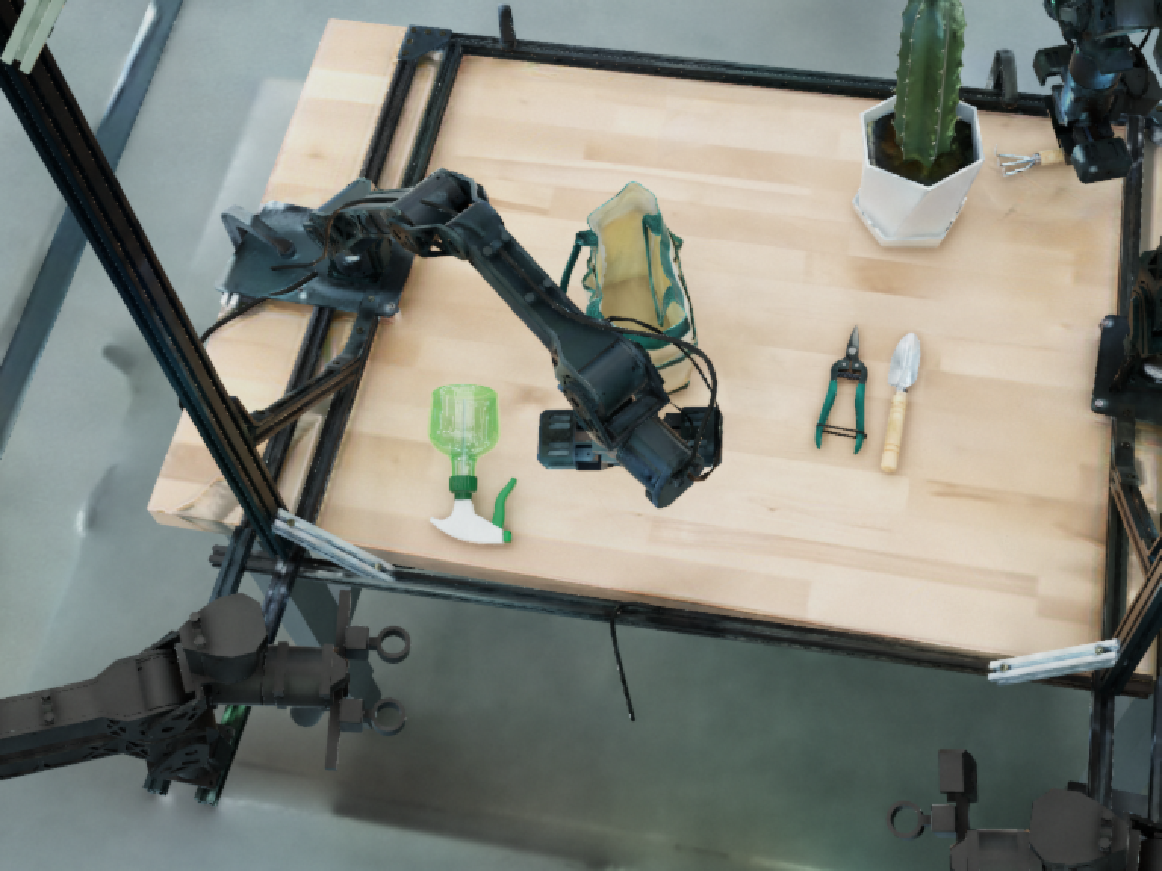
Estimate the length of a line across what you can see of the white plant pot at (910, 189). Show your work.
Physical size ≈ 12.8 cm
Edges: (862, 168), (975, 178)
Size in pixels = √((975 - 862)² + (178 - 168)²) = 113 px
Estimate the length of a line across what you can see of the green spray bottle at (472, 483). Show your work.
Physical size ≈ 17.3 cm
Edges: (469, 384), (475, 542)
Size in pixels = √((475 - 469)² + (542 - 384)²) = 158 px
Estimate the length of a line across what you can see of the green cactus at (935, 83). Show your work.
Physical size ≈ 6.7 cm
Edges: (897, 80), (960, 85)
Size in pixels = √((960 - 897)² + (85 - 80)²) = 63 px
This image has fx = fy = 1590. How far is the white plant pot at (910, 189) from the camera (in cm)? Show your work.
Depth = focal length × physical size / size in pixels = 1590 × 12.8 / 113 = 180.1 cm
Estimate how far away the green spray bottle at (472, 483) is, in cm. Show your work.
Depth = focal length × physical size / size in pixels = 1590 × 17.3 / 158 = 174.1 cm
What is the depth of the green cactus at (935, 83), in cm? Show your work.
Depth = focal length × physical size / size in pixels = 1590 × 6.7 / 63 = 169.1 cm
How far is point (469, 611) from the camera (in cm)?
261.3
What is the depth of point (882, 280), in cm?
185.9
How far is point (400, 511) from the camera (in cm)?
176.1
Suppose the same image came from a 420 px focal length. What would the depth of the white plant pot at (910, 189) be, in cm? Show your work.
Depth = focal length × physical size / size in pixels = 420 × 12.8 / 113 = 47.6 cm
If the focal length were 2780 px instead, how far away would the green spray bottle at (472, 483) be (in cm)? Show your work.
Depth = focal length × physical size / size in pixels = 2780 × 17.3 / 158 = 304.4 cm
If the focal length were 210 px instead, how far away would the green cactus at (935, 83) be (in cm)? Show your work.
Depth = focal length × physical size / size in pixels = 210 × 6.7 / 63 = 22.3 cm
